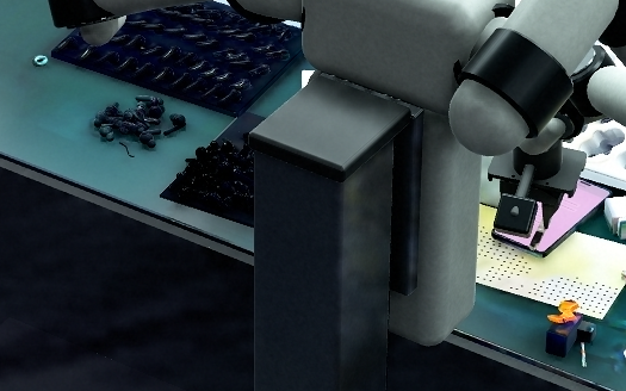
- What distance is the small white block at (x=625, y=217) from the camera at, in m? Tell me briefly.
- Roughly 3.60 m.
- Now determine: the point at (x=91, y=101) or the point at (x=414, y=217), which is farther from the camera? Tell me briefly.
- The point at (x=91, y=101) is deeper.
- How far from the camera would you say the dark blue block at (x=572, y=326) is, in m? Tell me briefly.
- Around 3.43 m.
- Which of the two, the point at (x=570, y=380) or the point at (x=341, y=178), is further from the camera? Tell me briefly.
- The point at (x=570, y=380) is further away.
